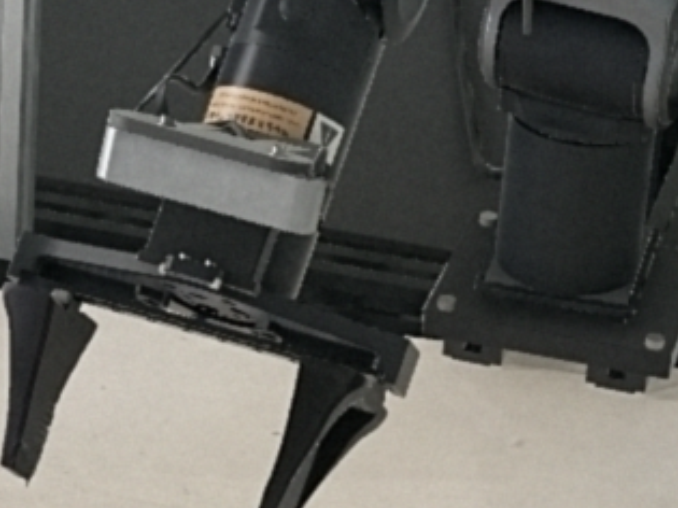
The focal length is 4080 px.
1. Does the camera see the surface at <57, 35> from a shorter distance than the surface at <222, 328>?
No
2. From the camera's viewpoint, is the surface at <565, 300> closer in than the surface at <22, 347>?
No
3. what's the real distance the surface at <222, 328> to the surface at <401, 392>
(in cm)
7
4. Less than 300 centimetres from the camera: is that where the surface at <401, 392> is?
Yes
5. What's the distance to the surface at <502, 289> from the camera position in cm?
199
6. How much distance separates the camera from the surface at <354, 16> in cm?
158
